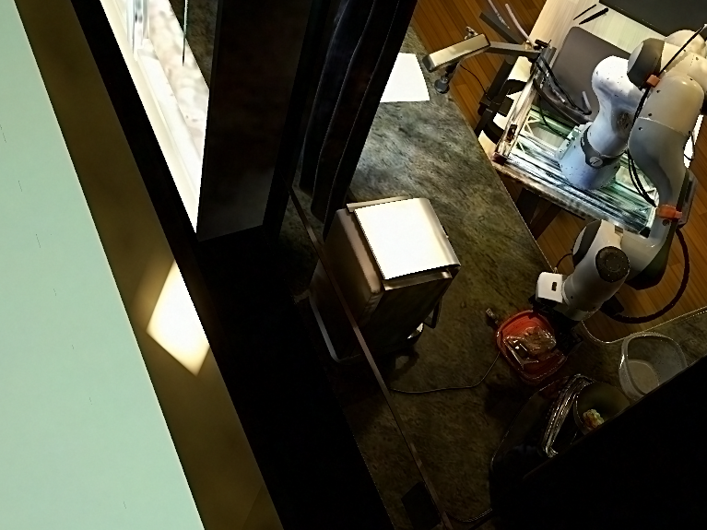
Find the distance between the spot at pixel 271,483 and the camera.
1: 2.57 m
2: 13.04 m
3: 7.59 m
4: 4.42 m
1
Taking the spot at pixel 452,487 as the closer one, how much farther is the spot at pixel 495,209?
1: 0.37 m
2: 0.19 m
1
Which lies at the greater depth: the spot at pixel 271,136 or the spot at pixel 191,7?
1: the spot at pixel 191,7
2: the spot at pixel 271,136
1
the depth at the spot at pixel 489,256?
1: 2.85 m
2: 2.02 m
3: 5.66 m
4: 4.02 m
2
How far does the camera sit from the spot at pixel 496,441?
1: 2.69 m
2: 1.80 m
2
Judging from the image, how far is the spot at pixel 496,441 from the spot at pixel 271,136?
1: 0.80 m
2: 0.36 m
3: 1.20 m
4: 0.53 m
1
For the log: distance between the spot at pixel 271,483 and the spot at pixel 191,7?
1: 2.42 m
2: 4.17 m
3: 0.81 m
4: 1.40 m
4
